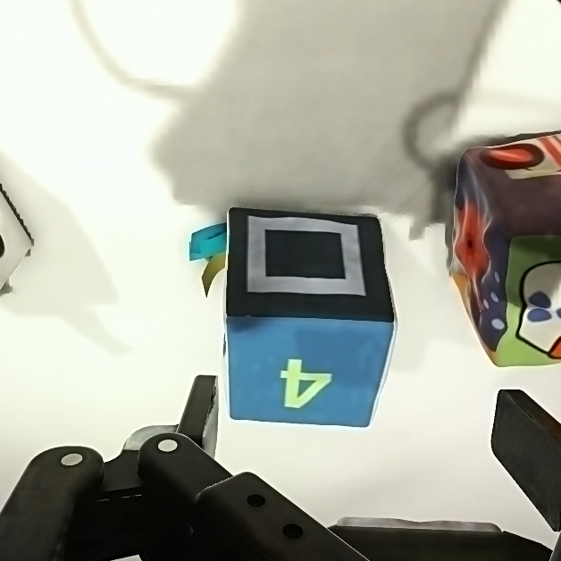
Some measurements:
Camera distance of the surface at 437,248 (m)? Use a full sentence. Along the camera's viewing axis, the surface at 437,248 is 0.279 m out.
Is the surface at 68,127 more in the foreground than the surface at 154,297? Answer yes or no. Yes
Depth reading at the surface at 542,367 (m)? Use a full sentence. The camera sees the surface at 542,367 at a depth of 0.344 m.
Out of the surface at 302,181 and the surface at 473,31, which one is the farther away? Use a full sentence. Of the surface at 302,181 and the surface at 473,31, the more remote from the camera is the surface at 302,181.
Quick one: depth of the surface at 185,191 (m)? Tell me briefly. The depth of the surface at 185,191 is 0.259 m.
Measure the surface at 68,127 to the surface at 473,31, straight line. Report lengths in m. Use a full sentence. The Euclidean distance from the surface at 68,127 to the surface at 473,31 measures 0.189 m.
